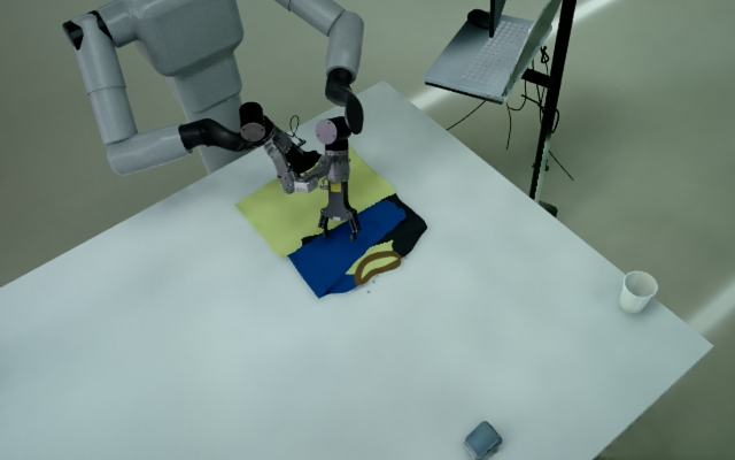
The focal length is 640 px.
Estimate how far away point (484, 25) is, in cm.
191.1
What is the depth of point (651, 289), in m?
1.422
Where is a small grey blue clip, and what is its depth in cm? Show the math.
Location: (480, 439)
Endpoints: (468, 451), (495, 430)
Apparent span = √((495 − 468)² + (451 − 430)²) = 34 px
Physical span ≈ 7.0 cm
Depth = focal length × physical span / apparent span = 640 × 7.0 / 34 = 131.8 cm
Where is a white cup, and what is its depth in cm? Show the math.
Location: (637, 299)
Endpoints: (621, 306), (648, 275)
Apparent span = √((648 − 621)² + (306 − 275)²) = 41 px
Physical span ≈ 9.4 cm
Depth = focal length × physical span / apparent span = 640 × 9.4 / 41 = 146.7 cm
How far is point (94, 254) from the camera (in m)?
1.669
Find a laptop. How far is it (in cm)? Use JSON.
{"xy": [487, 77], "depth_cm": 177.9}
